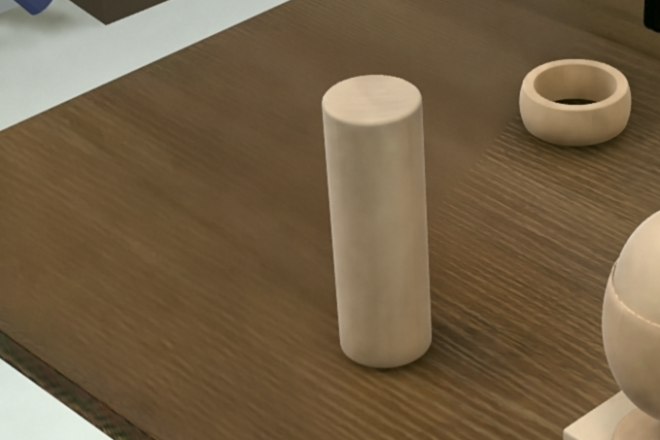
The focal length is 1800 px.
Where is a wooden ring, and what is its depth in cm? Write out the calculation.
Pixel: (586, 125)
Edges: (519, 102), (630, 102)
Size in the image = 630 − 519 = 111 px
Physical size ≈ 4.2 cm
Depth = focal length × physical size ÷ size in the image = 1800 × 4.2 ÷ 111 = 68.1 cm
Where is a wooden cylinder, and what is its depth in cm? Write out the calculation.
Pixel: (383, 190)
Edges: (369, 74), (390, 368)
Size in the image = √((390 − 369)² + (368 − 74)²) = 295 px
Physical size ≈ 9.4 cm
Depth = focal length × physical size ÷ size in the image = 1800 × 9.4 ÷ 295 = 57.4 cm
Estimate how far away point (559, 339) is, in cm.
57.9
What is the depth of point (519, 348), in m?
0.576
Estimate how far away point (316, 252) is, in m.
0.622
